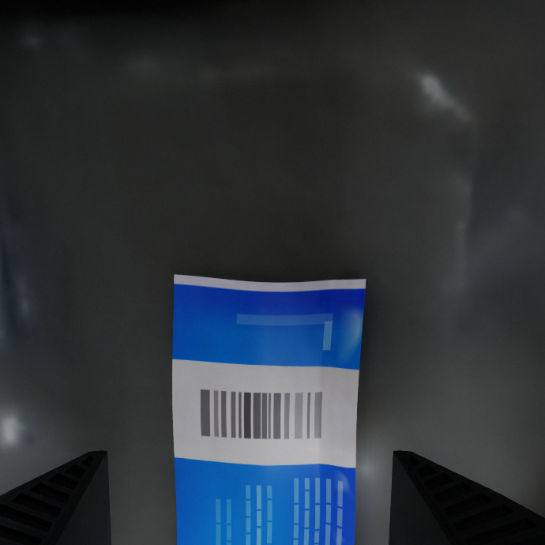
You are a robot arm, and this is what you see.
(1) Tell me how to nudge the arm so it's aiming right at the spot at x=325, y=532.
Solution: right: 0.024 m, down: 0.030 m
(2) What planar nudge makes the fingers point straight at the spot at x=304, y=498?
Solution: right: 0.018 m, down: 0.018 m
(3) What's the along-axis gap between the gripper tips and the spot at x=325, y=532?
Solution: 0.025 m
